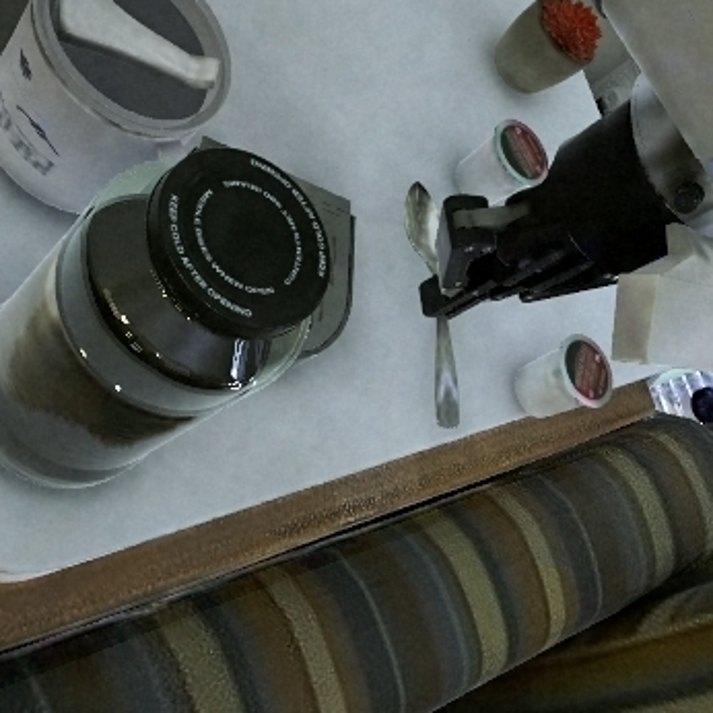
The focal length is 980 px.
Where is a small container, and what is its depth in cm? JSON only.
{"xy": [540, 56], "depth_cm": 71.3}
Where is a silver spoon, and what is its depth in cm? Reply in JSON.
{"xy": [442, 363], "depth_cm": 56.5}
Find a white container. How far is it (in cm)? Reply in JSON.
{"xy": [25, 120], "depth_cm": 43.2}
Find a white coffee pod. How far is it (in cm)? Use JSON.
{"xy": [551, 392], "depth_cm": 62.5}
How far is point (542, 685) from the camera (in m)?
0.76
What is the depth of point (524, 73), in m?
0.73
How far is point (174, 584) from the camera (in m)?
0.51
